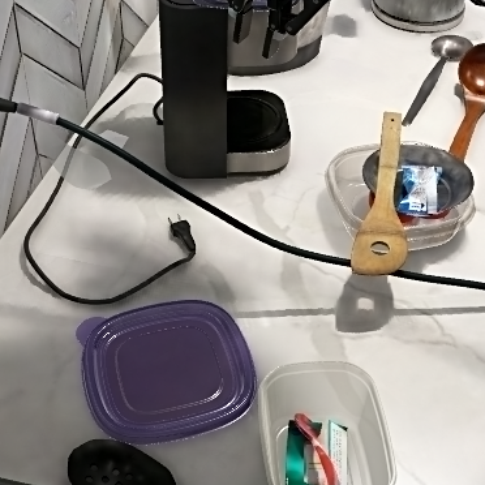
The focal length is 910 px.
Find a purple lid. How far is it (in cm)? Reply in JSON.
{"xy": [196, 347], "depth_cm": 96.3}
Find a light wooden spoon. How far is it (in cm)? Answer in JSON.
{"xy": [370, 232], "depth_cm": 101.1}
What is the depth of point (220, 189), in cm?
117.1
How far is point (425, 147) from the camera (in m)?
1.149
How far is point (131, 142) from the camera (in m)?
1.245
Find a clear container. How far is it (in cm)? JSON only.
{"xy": [310, 386], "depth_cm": 87.6}
